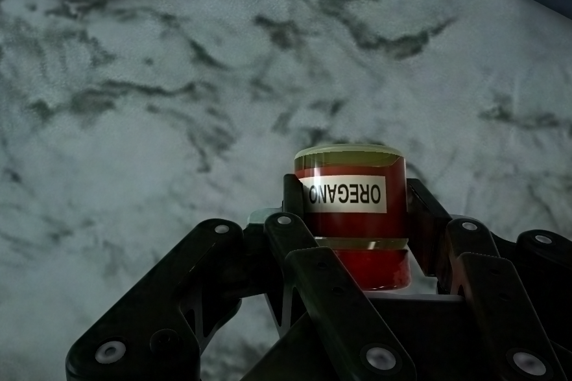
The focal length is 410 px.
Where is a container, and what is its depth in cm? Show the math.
Pixel: (349, 193)
Endpoints: (348, 143), (353, 249)
Size in pixels = sqrt((353 - 348)^2 + (249 - 143)^2) = 106 px
Actual size: about 3.7 cm
Depth = focal length * actual size / size in pixels = 410 * 3.7 / 106 = 14.3 cm
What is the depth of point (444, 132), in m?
0.230
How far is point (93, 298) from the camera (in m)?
0.219
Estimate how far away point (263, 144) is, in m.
0.229
